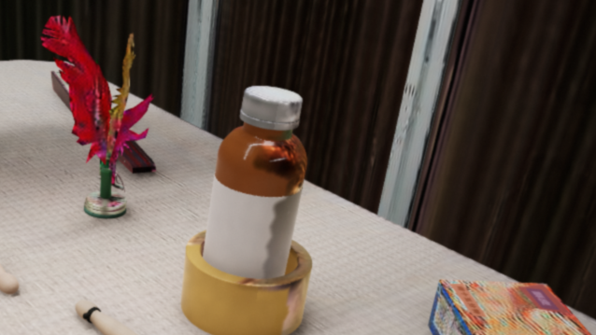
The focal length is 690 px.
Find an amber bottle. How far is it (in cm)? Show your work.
Position in the image: (262, 224)
Edges: (243, 276), (267, 129)
Span in the image = sqrt((267 - 243)**2 + (276 - 129)**2) = 149 px
Real span ~ 10.6 cm
Depth = focal length * real span / span in the image = 690 * 10.6 / 149 = 49.1 cm
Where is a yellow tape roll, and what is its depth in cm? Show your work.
Position in the image: (283, 304)
Edges: (182, 280), (306, 295)
Span in the image = sqrt((306 - 182)**2 + (295 - 280)**2) = 125 px
Real span ~ 9.3 cm
Depth = focal length * real span / span in the image = 690 * 9.3 / 125 = 51.3 cm
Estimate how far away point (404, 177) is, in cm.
83.2
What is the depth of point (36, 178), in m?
0.703
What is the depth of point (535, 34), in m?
0.743
